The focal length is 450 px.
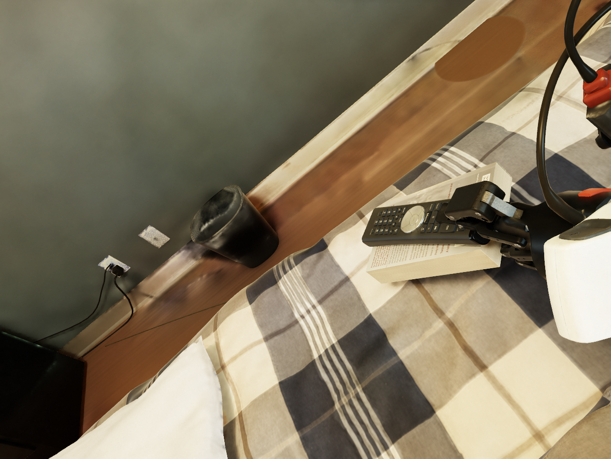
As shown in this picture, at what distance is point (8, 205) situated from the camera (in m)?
1.681

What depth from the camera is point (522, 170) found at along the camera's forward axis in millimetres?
570

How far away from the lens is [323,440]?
551 mm

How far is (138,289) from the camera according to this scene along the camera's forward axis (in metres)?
2.102

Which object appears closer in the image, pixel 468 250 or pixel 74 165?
pixel 468 250

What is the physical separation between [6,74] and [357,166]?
4.056 feet

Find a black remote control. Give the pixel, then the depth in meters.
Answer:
(386, 230), 0.532 meters

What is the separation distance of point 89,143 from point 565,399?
5.426ft

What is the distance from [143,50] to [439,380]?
1.432m

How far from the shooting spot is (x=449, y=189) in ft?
1.672

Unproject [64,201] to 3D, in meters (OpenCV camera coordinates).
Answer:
(-0.932, -0.110, 1.737)

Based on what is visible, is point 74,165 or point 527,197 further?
point 74,165

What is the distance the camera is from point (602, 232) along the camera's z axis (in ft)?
0.848

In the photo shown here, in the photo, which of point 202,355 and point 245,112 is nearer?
point 202,355

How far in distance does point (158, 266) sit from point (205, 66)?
94.3 centimetres

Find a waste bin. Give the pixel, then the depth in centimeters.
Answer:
[228,224], 160.8 centimeters

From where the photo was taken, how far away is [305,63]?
1705mm

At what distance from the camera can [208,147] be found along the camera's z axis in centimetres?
178.3

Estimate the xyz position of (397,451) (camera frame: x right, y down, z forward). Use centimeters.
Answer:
(10.3, 24.7, 50.0)
